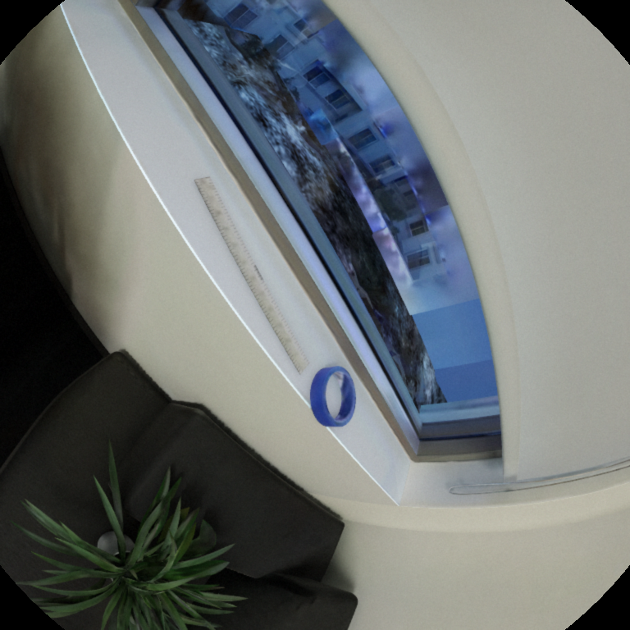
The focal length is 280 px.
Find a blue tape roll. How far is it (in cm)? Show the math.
Pixel: (321, 390)
Endpoints: (333, 366), (333, 426)
Apparent span = 426 - 366 = 60 px
True span ≈ 9.3 cm
Distance from the camera = focal length × true span / apparent span = 280 × 9.3 / 60 = 43.4 cm
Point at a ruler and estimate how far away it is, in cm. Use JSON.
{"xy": [262, 295], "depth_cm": 37.1}
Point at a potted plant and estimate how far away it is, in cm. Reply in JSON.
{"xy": [139, 565], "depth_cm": 28.7}
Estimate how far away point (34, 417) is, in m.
0.544
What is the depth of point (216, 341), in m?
0.393
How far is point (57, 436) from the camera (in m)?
0.387
